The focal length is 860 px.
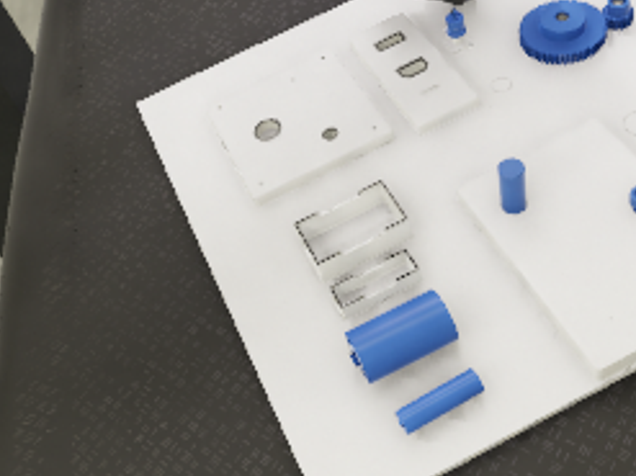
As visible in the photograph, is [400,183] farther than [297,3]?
No

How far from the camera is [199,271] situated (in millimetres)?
592

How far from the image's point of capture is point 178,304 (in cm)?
57.9

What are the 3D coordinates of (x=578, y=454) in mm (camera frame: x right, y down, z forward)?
(137, 113, 469)

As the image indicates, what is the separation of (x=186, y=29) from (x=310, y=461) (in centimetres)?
41.7

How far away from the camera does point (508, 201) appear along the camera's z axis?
532 mm

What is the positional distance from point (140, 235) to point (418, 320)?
0.232 metres

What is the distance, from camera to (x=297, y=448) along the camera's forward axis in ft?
1.633

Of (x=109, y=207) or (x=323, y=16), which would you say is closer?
(x=109, y=207)

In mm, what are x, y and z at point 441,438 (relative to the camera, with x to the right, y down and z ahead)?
(67, 109, 483)

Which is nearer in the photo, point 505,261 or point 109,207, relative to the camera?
point 505,261

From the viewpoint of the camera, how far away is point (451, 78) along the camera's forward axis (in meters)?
0.625

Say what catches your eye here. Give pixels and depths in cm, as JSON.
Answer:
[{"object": "thin blue cylinder", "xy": [413, 420], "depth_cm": 47.9}, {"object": "large blue cylinder", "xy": [423, 312], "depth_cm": 49.3}]

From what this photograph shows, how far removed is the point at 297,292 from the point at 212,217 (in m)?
0.094

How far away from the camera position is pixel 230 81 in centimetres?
68.8

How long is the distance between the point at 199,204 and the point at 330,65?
0.151 metres

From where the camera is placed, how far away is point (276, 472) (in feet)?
1.636

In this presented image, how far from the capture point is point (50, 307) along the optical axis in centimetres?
60.4
